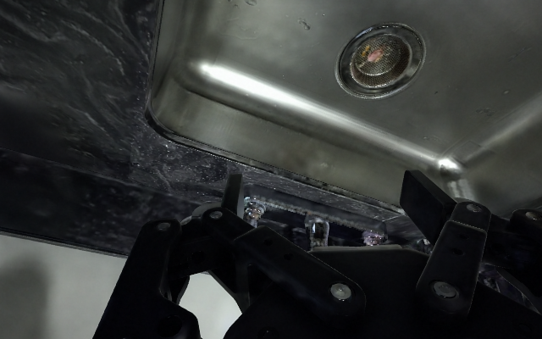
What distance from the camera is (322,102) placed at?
472 mm

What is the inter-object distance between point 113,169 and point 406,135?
46.6 cm

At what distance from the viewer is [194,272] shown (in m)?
0.11

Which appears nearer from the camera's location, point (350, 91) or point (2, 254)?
point (2, 254)

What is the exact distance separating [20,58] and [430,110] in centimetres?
52.0

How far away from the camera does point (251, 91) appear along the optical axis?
447 millimetres

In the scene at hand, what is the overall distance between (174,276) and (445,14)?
0.41m

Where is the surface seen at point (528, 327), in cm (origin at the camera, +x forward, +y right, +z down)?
(7.1, 6.1, 3.8)

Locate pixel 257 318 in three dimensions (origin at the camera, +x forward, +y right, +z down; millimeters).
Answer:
(74, -3, 37)

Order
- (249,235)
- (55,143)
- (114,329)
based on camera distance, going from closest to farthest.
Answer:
1. (114,329)
2. (249,235)
3. (55,143)

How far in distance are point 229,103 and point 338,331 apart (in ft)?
1.28

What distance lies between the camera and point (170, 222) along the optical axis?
0.357 ft

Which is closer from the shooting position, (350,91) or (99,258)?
(99,258)

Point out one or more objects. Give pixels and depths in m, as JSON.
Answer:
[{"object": "sink strainer", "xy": [365, 73], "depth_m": 0.448}]

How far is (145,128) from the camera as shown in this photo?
1.103ft

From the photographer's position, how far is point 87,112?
0.32m

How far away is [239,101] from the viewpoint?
1.445ft

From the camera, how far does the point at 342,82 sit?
1.467ft
